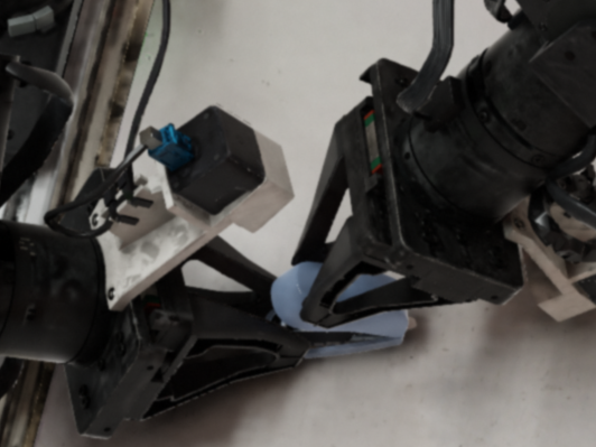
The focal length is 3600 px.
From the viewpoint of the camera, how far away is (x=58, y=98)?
1515 mm

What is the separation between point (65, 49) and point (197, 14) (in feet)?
0.234

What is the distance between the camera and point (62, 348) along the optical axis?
4.968 feet

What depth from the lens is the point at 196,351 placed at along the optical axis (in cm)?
152.5

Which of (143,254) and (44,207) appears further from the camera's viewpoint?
(44,207)

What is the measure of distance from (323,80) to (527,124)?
0.248 meters

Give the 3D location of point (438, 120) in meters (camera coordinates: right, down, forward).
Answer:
(0.057, -0.042, 1.464)

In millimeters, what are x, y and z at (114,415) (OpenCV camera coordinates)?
(-77, 81, 1520)

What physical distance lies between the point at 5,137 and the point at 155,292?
9.1 cm

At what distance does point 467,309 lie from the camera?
1.597 m

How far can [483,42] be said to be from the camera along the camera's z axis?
1.690 metres

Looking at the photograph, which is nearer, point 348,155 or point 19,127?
point 348,155

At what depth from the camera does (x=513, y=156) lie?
4.775 feet

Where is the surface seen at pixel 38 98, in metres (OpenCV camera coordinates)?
(-0.118, -0.057, 1.643)

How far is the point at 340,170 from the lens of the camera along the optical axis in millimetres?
1522

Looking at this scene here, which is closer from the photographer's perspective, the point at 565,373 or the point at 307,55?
the point at 565,373

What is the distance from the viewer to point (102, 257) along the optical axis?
151.7cm

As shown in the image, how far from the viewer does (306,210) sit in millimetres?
1632

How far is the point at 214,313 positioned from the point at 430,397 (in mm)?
110

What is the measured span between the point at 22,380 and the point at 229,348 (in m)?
0.093

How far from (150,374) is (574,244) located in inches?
7.28
